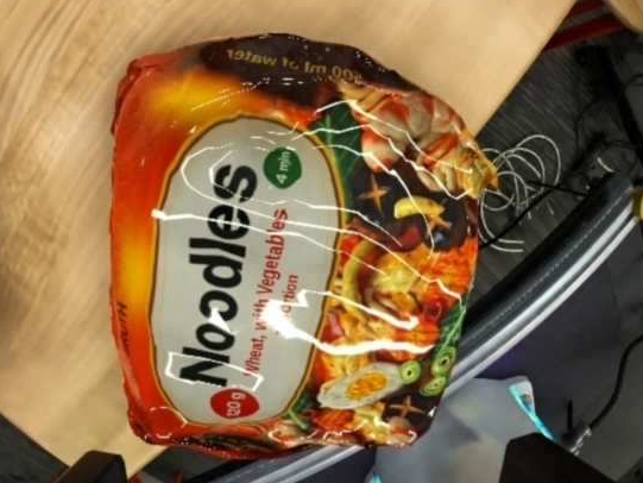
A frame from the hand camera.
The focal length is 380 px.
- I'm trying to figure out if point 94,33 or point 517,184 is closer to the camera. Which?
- point 94,33
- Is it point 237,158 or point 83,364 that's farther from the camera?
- point 83,364
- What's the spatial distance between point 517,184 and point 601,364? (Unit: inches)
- 41.0 inches
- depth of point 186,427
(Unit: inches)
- 5.1 inches
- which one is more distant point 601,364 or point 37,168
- point 601,364
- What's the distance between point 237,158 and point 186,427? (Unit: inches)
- 4.1 inches
